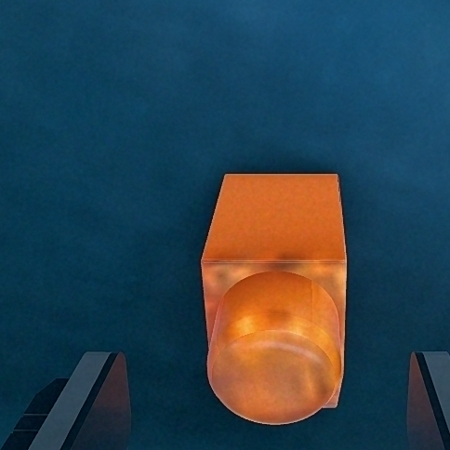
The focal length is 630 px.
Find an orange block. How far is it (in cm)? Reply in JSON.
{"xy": [256, 326], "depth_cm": 11.4}
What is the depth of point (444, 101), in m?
0.156
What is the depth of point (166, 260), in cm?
17.7
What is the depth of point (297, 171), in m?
0.164
